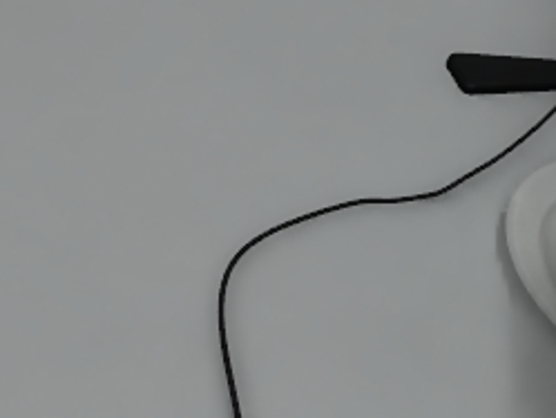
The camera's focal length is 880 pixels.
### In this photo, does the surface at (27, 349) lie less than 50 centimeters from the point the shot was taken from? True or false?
true

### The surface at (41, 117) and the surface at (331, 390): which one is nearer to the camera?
the surface at (331, 390)

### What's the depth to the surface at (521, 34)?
63.6 centimeters

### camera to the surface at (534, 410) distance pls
41.3 centimeters

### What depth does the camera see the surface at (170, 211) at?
45.8 centimeters

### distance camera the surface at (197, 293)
42.5 centimeters

